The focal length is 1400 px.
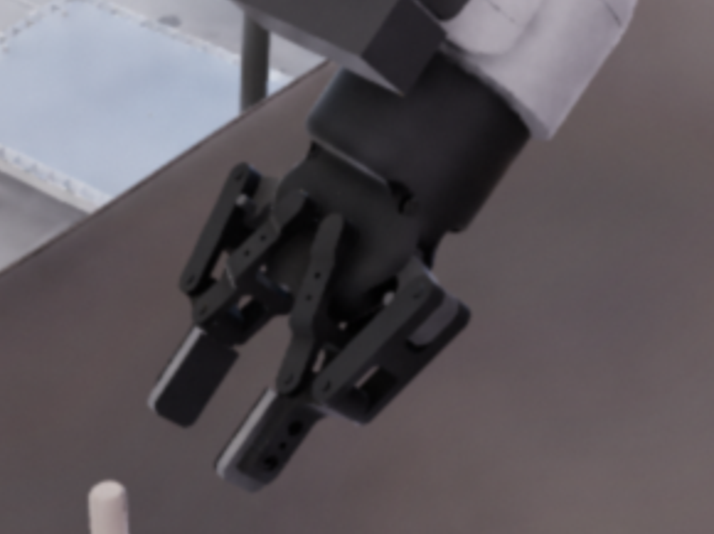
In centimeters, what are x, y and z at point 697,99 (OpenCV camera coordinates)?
(23.2, -11.3, 98.2)

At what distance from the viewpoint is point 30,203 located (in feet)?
4.463

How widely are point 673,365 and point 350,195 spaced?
32.0 cm

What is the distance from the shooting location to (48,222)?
52.72 inches

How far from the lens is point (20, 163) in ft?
4.418

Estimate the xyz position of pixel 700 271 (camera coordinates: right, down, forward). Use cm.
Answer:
(20.4, 0.4, 84.8)

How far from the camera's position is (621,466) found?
0.724 m

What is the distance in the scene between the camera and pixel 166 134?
4.547ft

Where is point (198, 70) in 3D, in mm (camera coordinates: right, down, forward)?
(-167, -205, 1480)

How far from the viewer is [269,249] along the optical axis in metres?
0.540

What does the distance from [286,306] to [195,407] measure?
5.5 cm

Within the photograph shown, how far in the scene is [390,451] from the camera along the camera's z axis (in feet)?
2.315

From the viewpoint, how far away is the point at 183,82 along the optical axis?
1459 mm

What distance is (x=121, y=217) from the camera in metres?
0.811
